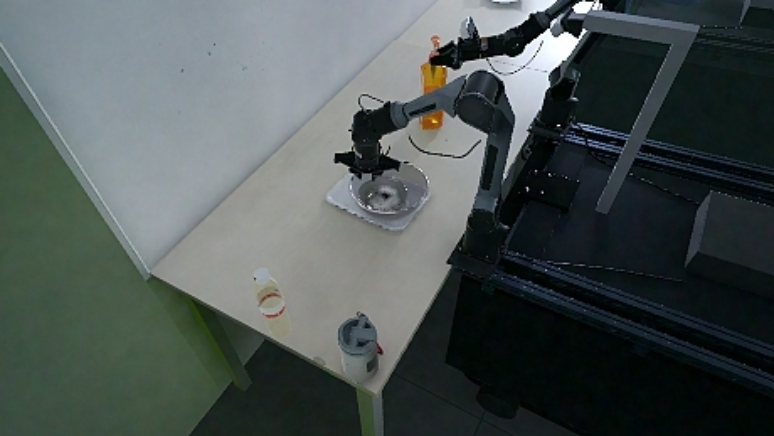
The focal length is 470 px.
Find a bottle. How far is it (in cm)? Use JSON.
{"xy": [281, 322], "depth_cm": 102.9}
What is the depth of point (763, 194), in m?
1.233
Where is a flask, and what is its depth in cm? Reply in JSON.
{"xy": [364, 344], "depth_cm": 90.7}
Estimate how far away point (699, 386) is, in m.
0.998
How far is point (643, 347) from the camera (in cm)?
100.4
